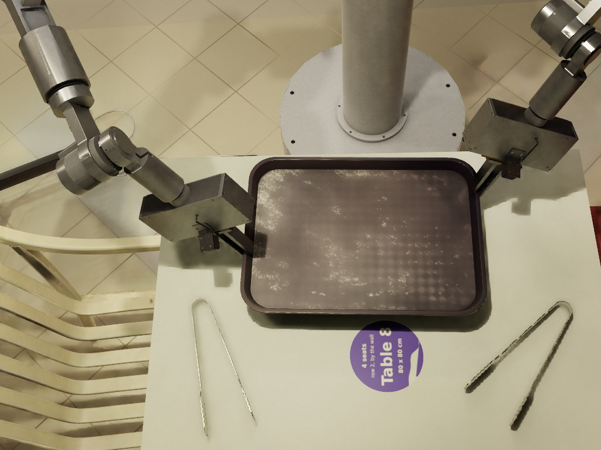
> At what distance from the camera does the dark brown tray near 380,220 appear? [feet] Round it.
Roughly 4ft.
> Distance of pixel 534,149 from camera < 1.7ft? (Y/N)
N.
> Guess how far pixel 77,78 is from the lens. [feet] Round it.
Roughly 4ft.
